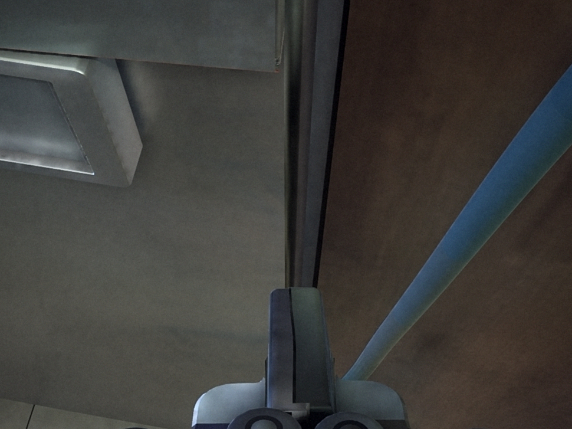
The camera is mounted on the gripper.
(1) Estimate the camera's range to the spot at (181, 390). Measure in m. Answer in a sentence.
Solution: It's about 0.523 meters away.
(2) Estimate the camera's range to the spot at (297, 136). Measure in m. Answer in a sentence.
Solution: It's about 0.187 meters away.
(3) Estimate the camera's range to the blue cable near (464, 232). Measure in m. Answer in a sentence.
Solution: It's about 0.165 meters away.
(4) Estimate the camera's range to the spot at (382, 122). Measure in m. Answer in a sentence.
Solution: It's about 0.191 meters away.
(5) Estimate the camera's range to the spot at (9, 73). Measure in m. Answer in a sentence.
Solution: It's about 0.151 meters away.
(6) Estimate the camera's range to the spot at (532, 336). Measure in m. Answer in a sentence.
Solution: It's about 0.316 meters away.
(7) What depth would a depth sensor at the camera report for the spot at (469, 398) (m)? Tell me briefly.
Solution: Roughly 0.432 meters.
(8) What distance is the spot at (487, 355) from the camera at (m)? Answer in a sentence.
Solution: That's 0.351 meters.
